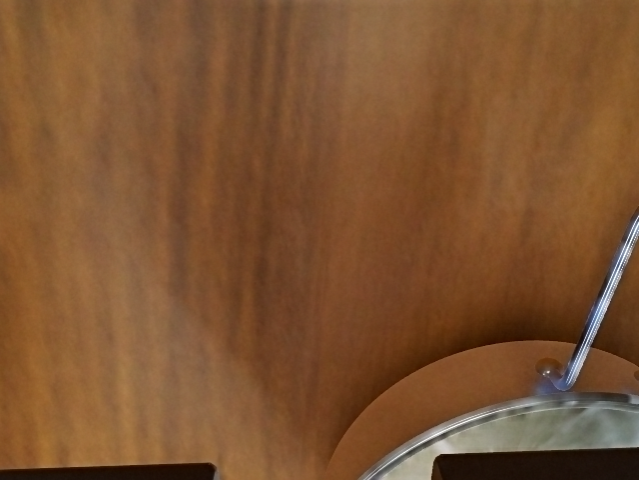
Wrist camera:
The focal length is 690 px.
Q: Is the surface at (76, 335) more remote from the camera than the surface at (372, 58)?
A: Yes
Q: The surface at (325, 415) farther than the surface at (140, 29) by? I need it in centimetres. Roughly is fine.
A: About 4 cm
Q: Depth to the surface at (313, 390), please. I need it in centimetres. Roughly is fine.
A: About 16 cm
Q: I want to know how far the surface at (138, 136) is from the camera. I need it in centimetres. Roughly is fine.
A: About 13 cm
Q: Tell me how far into the scene the surface at (389, 135) sits, measured from the camera. I need it in centimetres. Roughly is fine.
A: About 14 cm
Q: Work out how far the surface at (372, 58) is from the surface at (325, 415). I need it in centimetres. Roughly is fine.
A: About 9 cm
